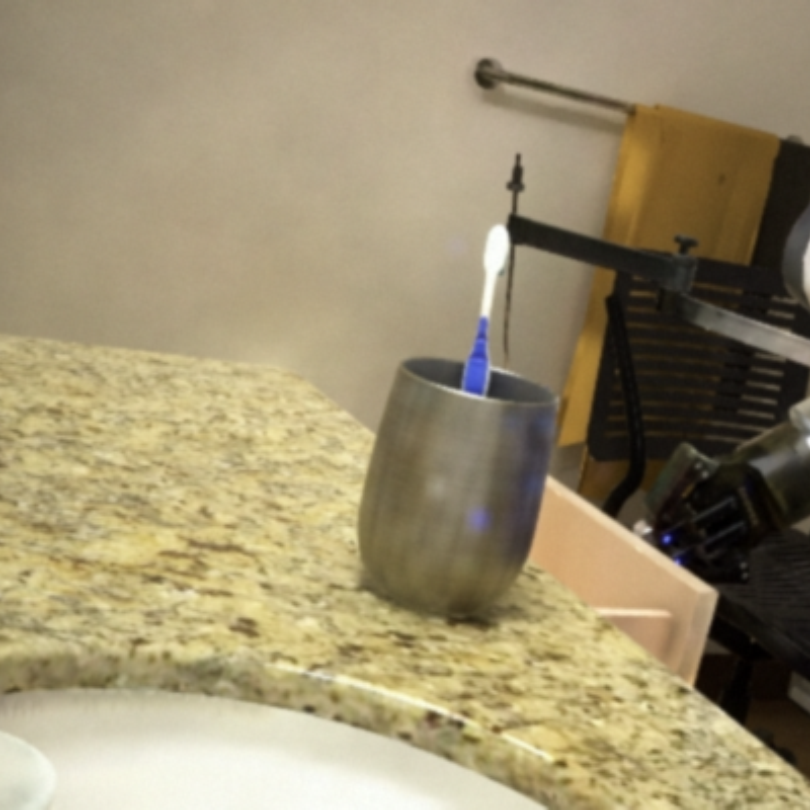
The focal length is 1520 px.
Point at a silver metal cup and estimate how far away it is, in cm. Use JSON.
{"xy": [456, 547], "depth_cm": 70.3}
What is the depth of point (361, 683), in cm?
62.7
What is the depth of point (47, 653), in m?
0.590
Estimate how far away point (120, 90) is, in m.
2.138
